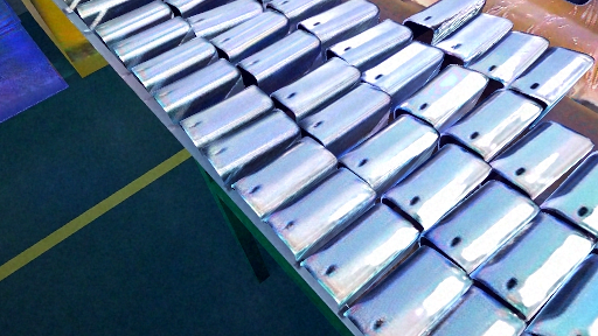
**Measured from the camera, is point (403, 105) farther than point (8, 41)?
A: No B: Yes**
A: No

**I want to know how far point (521, 57) is from point (541, 140).
A: 0.043 metres B: 0.079 metres**
B: 0.079 metres

**From the camera's viewpoint, is point (541, 140) closer in than point (409, 30)?
A: Yes B: No**
A: Yes

